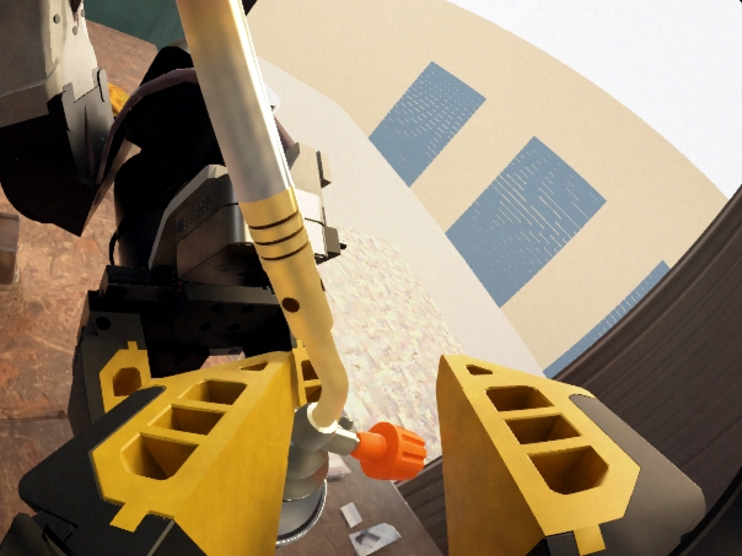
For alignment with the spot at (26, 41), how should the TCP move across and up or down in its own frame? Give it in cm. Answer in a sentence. You'd move 16.6 cm left and 10.7 cm up.
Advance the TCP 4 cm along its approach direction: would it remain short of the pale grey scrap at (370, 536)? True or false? true
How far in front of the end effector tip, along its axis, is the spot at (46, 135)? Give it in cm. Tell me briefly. 8.2 cm more.
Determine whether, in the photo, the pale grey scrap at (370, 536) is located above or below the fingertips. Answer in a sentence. In the photo, the pale grey scrap at (370, 536) is below the fingertips.
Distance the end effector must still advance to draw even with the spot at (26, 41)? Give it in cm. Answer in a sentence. That'd be 7.8 cm.
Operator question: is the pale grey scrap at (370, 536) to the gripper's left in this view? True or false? false
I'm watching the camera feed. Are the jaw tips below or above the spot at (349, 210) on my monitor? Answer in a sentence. The jaw tips appear below the spot at (349, 210) in the photo.
